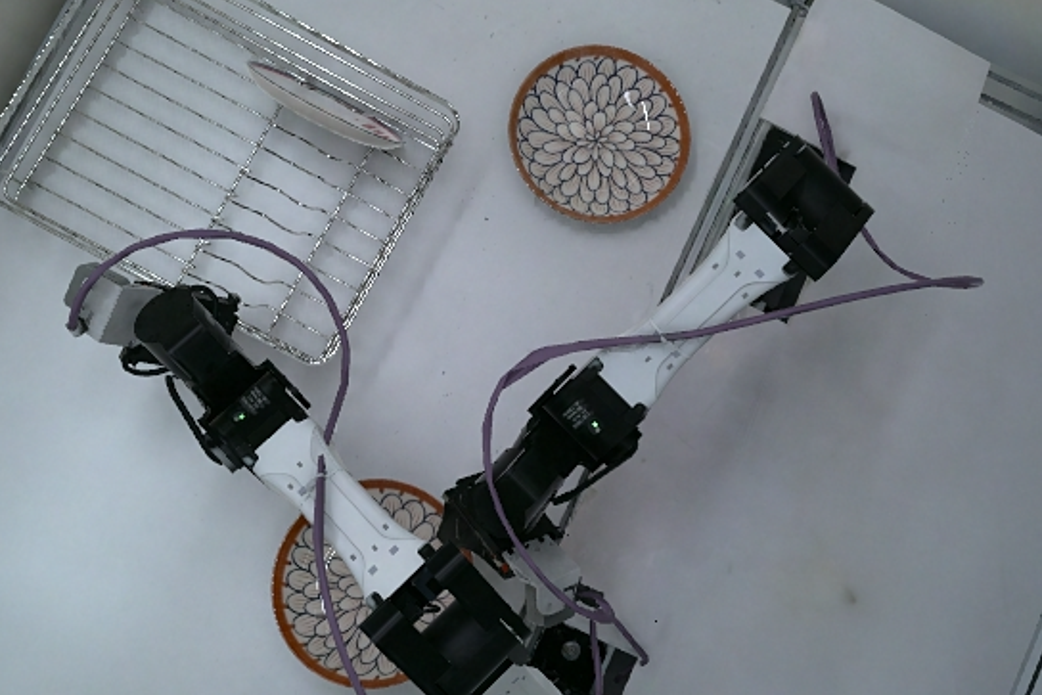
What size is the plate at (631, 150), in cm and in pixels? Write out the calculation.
Physical size ≈ 20.6 cm
Edge pixels: (533, 69), (664, 200)
Size in pixels = √((664 - 533)² + (200 - 69)²) = 185 px
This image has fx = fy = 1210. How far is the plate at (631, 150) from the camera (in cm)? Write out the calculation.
Depth = focal length × physical size / size in pixels = 1210 × 20.6 / 185 = 134.7 cm
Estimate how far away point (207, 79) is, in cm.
133.8
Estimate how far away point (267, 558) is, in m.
1.27
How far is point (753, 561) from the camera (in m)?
1.32
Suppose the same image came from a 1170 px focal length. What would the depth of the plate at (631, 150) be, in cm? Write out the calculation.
Depth = focal length × physical size / size in pixels = 1170 × 20.6 / 185 = 130.3 cm
